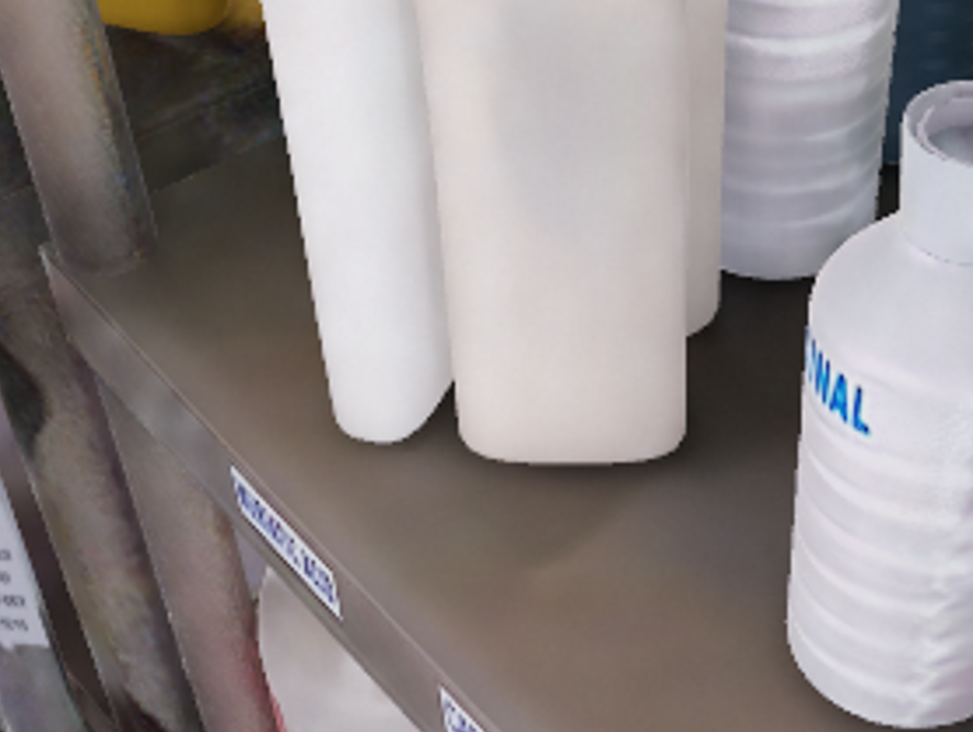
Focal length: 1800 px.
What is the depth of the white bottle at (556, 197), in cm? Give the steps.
Actual size: about 8.5 cm
Endpoints: (437, 197), (688, 197)
Size in pixels = 688 - 437 = 251 px
Distance = focal length * actual size / size in pixels = 1800 * 8.5 / 251 = 61.0 cm
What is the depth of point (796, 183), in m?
0.734
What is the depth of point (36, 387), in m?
0.895
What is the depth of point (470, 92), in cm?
57.7
